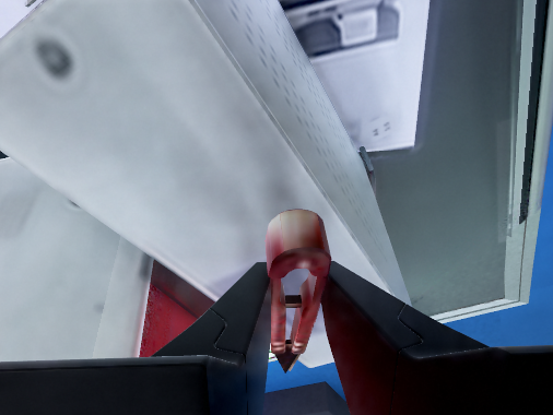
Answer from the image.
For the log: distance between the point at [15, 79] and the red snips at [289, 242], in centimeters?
7.8
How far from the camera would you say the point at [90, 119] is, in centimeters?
9.9
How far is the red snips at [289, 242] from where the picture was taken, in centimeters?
8.7
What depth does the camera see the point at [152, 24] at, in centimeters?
8.3
